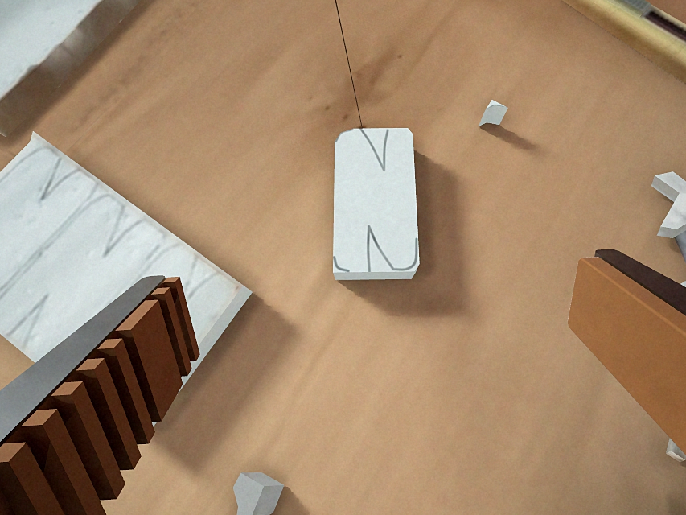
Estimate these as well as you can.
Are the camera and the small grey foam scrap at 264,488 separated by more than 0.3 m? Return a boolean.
false
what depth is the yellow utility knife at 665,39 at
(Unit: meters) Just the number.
0.174
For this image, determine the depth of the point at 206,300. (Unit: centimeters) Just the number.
14.9
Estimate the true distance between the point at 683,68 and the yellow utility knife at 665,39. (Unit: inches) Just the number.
0.6
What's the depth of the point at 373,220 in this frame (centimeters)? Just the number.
15.4
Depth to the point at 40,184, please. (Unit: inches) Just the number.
6.6
